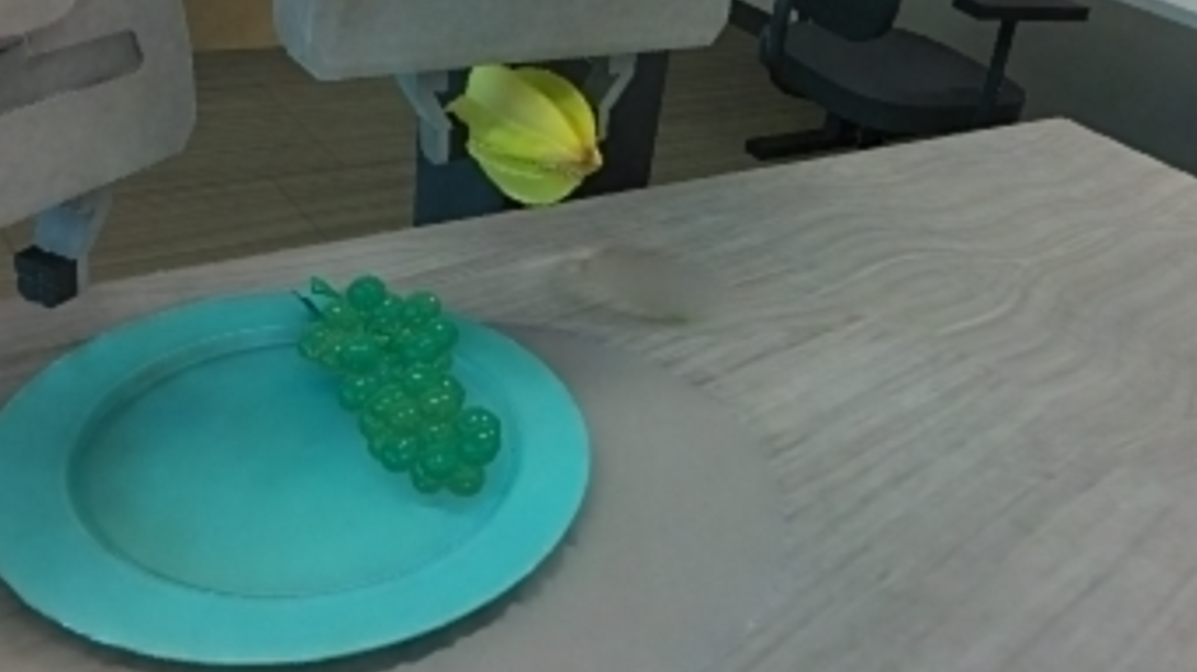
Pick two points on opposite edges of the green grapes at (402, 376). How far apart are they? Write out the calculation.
Physical span ≈ 5.6 cm
Opposite edges: (357, 418), (454, 329)
Span in pixels = √((454 − 357)² + (418 − 329)²) = 132 px
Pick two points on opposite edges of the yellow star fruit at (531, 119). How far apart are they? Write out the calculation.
Physical span ≈ 5.4 cm
Opposite edges: (483, 163), (572, 84)
Span in pixels = √((572 − 483)² + (163 − 84)²) = 119 px
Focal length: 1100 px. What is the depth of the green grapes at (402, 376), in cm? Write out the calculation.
Distance = focal length × physical span ÷ span in pixels = 1100 × 5.6 ÷ 132 = 46.7 cm
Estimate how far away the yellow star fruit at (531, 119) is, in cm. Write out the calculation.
Distance = focal length × physical span ÷ span in pixels = 1100 × 5.4 ÷ 119 = 49.9 cm
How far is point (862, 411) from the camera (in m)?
0.599
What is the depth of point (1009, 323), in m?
0.720
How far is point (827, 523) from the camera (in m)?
0.512
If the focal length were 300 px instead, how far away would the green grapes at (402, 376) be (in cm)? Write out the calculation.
Distance = focal length × physical span ÷ span in pixels = 300 × 5.6 ÷ 132 = 12.7 cm
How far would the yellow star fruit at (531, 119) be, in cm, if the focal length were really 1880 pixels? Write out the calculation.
Distance = focal length × physical span ÷ span in pixels = 1880 × 5.4 ÷ 119 = 85.3 cm
